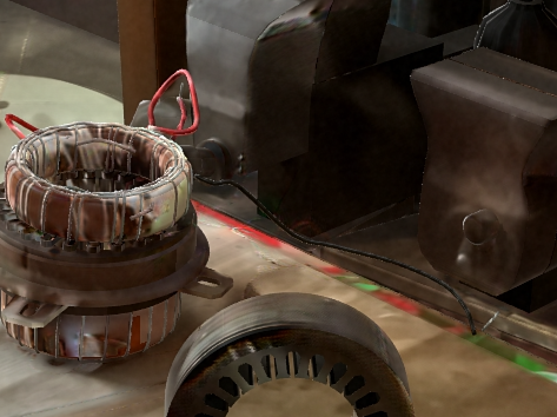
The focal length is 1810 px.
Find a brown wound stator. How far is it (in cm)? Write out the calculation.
Position in the image: (108, 194)
Endpoints: (82, 121), (127, 354)
Apparent span = √((127 - 82)² + (354 - 121)²) = 237 px
Physical span ≈ 11.3 cm
Distance from the camera = focal length × physical span / apparent span = 1810 × 11.3 / 237 = 86.3 cm
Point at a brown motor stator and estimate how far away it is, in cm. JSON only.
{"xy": [224, 370], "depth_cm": 68.1}
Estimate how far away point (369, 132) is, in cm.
115.5
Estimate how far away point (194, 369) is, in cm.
67.9
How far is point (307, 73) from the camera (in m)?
1.09
